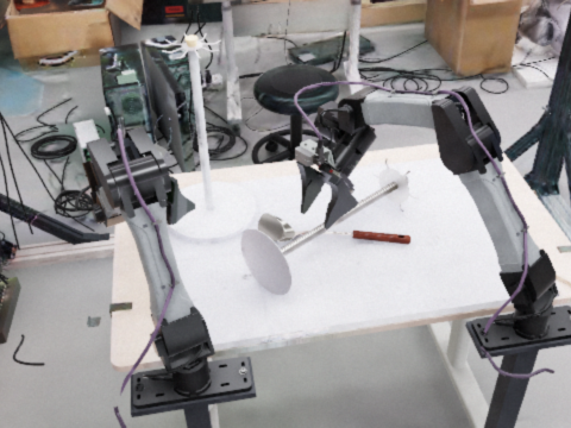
**In this picture, how far from the camera is the white stand at (221,218)?
1. 1.55 meters
2. 4.87 meters
3. 2.75 meters**
1

**What's the camera depth reading for the metal stand at (259,250)?
1. 0.64 meters
2. 1.34 meters**
2

**whats closer to the camera the spot at (533,184) or the spot at (538,397)
1. the spot at (538,397)
2. the spot at (533,184)**
1

**From the camera, how far is the spot at (515,293)?
1. 0.57 meters
2. 1.15 meters
3. 4.68 meters
4. 2.32 meters**
2

**From where this photo was taken, how far away is the spot at (209,220)?
1. 2.57 meters
2. 1.55 meters**
2

